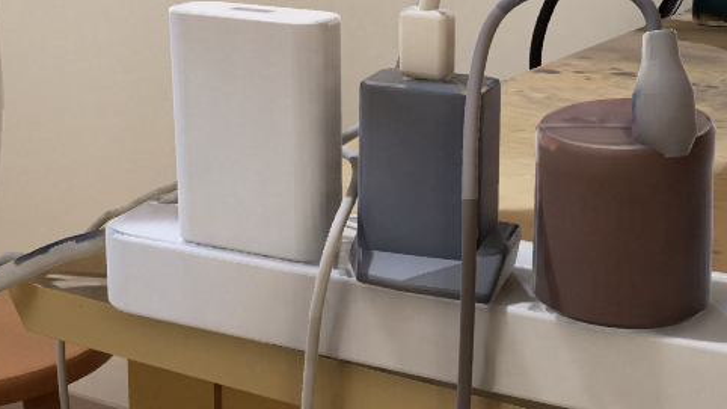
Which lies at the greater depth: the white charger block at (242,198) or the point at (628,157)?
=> Looks like the white charger block at (242,198).
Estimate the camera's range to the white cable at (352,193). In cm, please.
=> Its depth is about 37.1 cm.
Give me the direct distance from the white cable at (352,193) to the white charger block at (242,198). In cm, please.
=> About 3.5 cm apart.
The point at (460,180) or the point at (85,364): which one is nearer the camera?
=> Should be the point at (460,180).
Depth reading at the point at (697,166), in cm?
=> The point at (697,166) sits about 33.1 cm away.
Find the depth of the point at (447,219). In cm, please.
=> I'd say 35.6 cm.
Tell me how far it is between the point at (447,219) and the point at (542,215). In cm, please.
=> approx 2.7 cm
